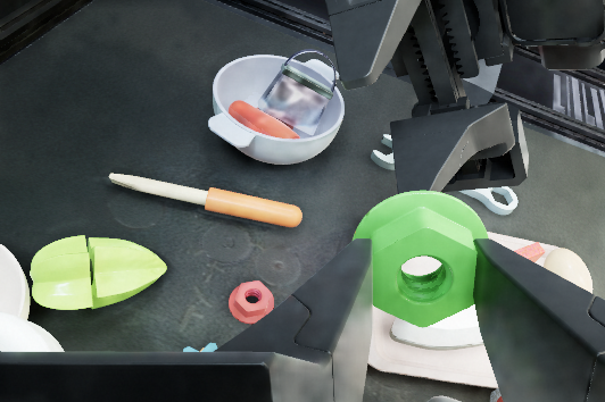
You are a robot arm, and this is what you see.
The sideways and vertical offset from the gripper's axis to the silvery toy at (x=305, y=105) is 7 centimeters to the left and 3 centimeters down.
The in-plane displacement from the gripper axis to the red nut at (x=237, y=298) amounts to 11 centimeters to the left and 14 centimeters down.
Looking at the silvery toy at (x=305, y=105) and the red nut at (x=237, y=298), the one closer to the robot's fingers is the red nut.
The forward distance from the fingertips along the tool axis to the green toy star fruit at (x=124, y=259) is 17 centimeters.
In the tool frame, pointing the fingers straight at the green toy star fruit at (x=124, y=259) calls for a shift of 17 centimeters to the left and 10 centimeters down.
